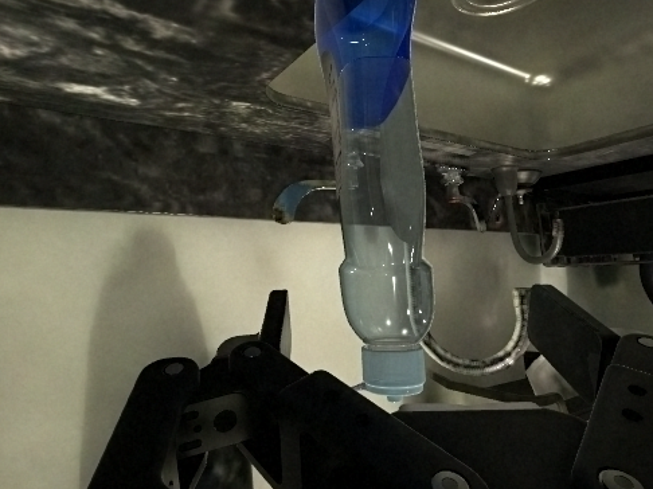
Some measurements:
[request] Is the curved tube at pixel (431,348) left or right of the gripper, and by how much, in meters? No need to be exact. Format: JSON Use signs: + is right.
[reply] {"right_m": 0.12}
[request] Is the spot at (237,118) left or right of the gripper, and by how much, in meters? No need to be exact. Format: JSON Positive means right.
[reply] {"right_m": -0.12}
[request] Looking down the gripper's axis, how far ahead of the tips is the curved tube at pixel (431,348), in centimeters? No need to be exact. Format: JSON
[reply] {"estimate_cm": 34}
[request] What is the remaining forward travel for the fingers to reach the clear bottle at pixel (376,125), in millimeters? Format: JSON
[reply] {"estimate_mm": 50}
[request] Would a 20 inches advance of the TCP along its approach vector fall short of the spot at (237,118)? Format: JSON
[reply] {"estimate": false}
